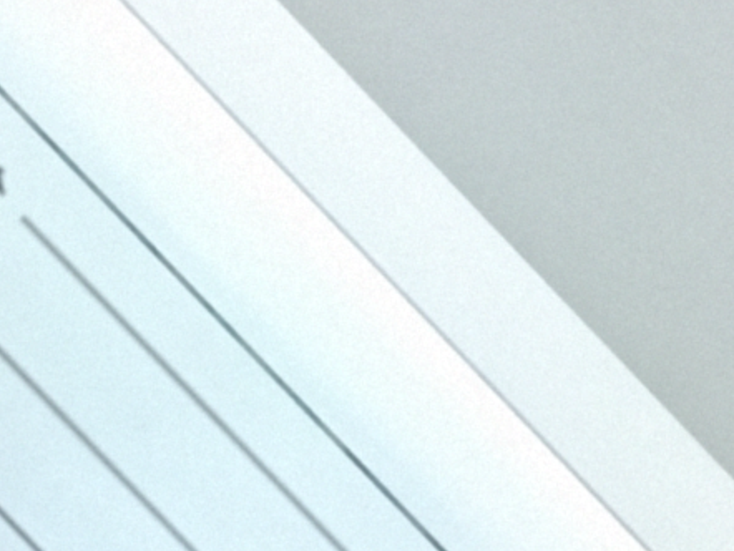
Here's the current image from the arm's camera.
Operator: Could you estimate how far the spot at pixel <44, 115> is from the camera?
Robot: Roughly 15.1 cm.
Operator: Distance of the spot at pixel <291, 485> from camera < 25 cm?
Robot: Yes.
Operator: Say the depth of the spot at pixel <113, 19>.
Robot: Roughly 16.2 cm.
